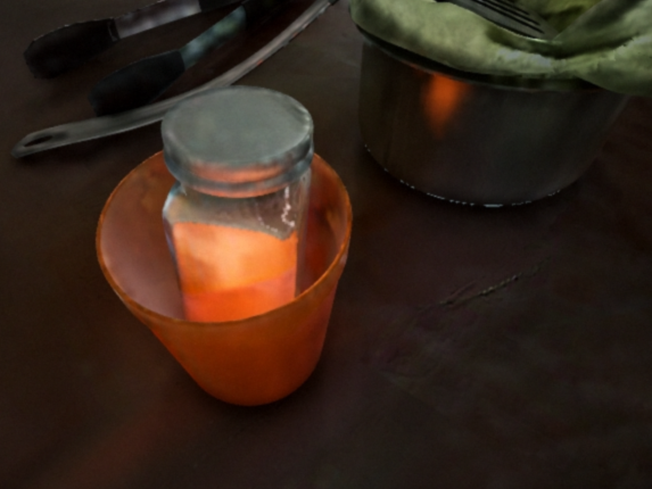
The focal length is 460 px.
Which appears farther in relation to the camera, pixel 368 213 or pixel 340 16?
pixel 340 16

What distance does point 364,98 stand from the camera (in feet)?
0.829

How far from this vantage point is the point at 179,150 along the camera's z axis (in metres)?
0.113

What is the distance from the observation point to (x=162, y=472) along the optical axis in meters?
0.167

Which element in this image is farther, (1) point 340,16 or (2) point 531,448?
(1) point 340,16

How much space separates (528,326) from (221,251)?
145 millimetres

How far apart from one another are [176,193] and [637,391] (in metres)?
0.192

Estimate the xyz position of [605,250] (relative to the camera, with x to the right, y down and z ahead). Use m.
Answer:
(0.135, 0.003, 0.237)

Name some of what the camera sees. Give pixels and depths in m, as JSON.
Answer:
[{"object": "black utensils", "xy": [163, 73], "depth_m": 0.299}]

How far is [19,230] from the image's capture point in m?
0.237

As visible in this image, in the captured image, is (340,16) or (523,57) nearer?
(523,57)

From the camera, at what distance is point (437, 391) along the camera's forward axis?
0.190m

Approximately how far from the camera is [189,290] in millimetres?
150

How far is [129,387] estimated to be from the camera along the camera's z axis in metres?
0.187

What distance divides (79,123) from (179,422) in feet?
0.655

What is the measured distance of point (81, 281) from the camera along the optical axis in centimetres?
21.8

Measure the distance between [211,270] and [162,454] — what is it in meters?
0.084

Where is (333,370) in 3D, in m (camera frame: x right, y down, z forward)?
(0.003, 0.053, 0.194)
